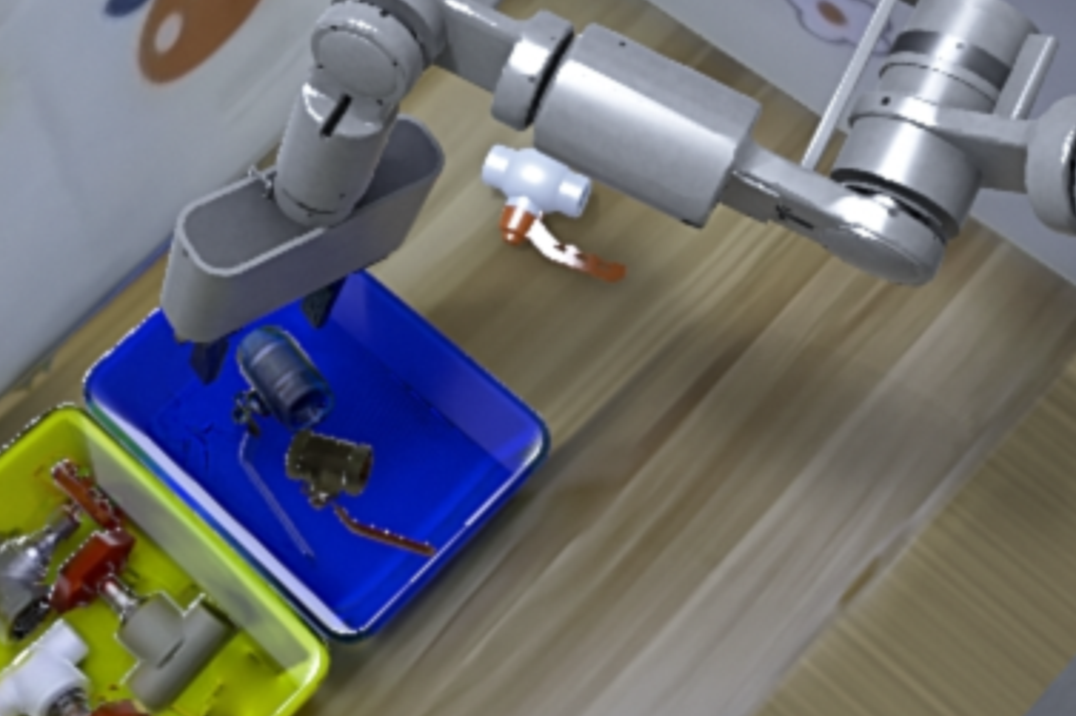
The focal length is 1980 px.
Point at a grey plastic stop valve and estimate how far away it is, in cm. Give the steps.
Pixel: (175, 668)
Endpoints: (72, 556), (200, 673)
Apparent span = √((200 − 72)² + (673 − 556)²) = 173 px
Physical span ≈ 10.6 cm
Depth = focal length × physical span / apparent span = 1980 × 10.6 / 173 = 121.3 cm
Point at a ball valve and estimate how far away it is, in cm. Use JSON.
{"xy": [346, 463], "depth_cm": 125.1}
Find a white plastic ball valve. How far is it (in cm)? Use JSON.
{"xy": [549, 186], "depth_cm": 134.8}
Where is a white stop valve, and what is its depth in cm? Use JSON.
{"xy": [52, 706], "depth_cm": 117.4}
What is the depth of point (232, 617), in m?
1.23
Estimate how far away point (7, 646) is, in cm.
123.2
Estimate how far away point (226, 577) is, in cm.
119.4
